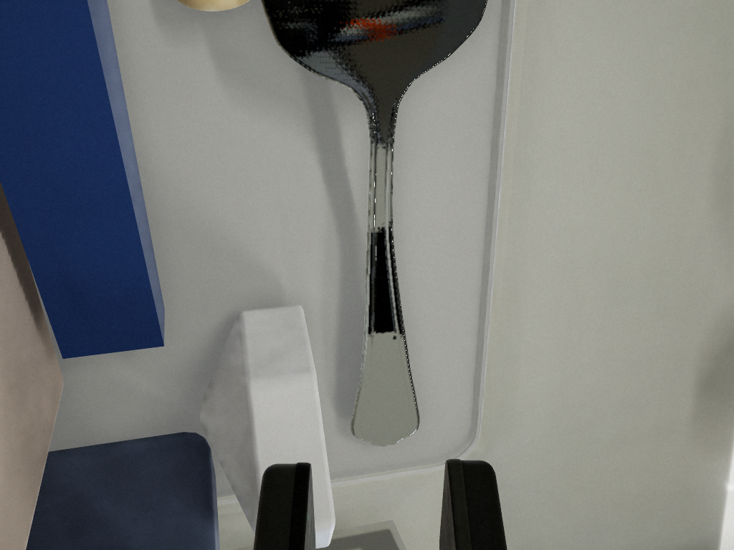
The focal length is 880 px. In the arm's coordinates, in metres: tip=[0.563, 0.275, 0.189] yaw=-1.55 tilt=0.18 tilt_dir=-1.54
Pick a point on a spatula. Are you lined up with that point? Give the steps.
Spatula: pixel (386, 53)
Where the gripper would land: (295, 167)
Gap right in the picture: about 0.018 m
Gap up in the picture: about 0.031 m
Picture right, in the arm's axes = (cos(yaw), sin(yaw)) = (cos(-1.55), sin(-1.55)) = (0.021, -1.000)
Picture up, in the arm's axes = (-sin(yaw), cos(yaw)) = (1.000, 0.021)
Move = gap right * picture right + gap up * picture up = 0.018 * (0.021, -1.000) + 0.031 * (1.000, 0.021) = (0.031, -0.017) m
New position = tip + move = (0.563, 0.275) + (0.031, -0.017) = (0.594, 0.258) m
Distance to move = sqrt(0.031^2 + (-0.017)^2) = 0.035 m
Lined up (within 0.02 m)? 0.035 >= 0.02, so no
